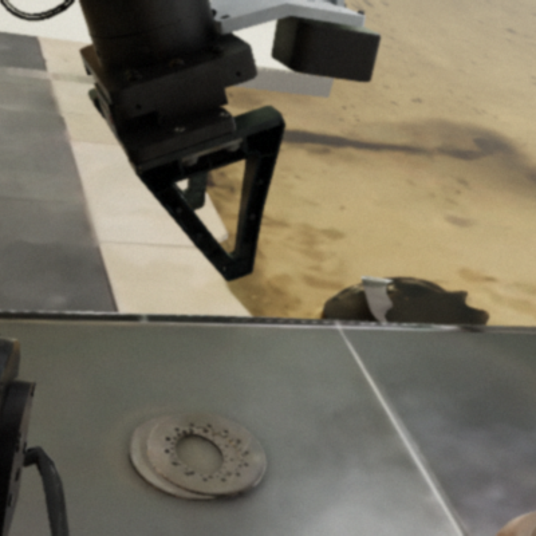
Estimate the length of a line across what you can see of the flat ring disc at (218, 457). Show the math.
Real size: about 9.5 cm
Endpoints: (147, 440), (265, 469)
Size in the image = sqrt((265 - 147)^2 + (469 - 440)^2) = 122 px
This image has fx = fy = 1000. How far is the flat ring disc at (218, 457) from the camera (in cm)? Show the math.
Distance = focal length * real size / size in the image = 1000 * 9.5 / 122 = 77.9 cm
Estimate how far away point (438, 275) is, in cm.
150.2
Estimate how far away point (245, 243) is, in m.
0.460
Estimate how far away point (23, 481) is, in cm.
72.1
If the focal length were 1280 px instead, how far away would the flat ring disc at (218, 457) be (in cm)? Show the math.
Distance = focal length * real size / size in the image = 1280 * 9.5 / 122 = 99.7 cm
